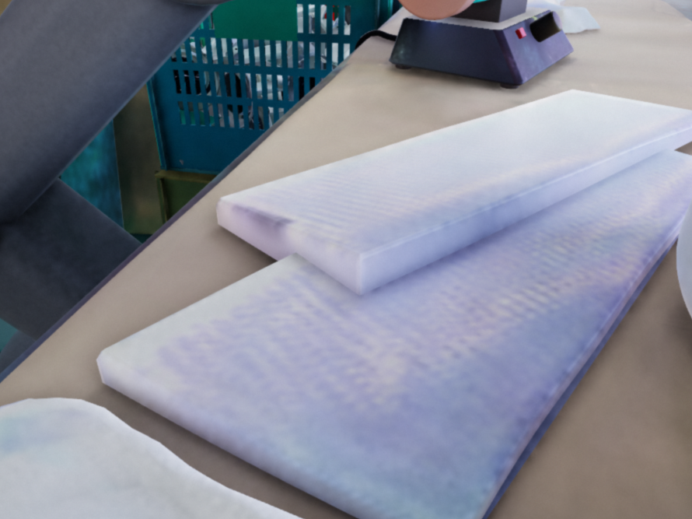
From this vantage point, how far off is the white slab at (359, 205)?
23.7 centimeters
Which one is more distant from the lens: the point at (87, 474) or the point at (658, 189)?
the point at (658, 189)
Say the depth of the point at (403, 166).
28.2 centimeters
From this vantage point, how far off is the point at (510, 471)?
15.7 centimeters
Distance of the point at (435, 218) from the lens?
22.1 centimeters
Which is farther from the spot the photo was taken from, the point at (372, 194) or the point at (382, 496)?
the point at (372, 194)
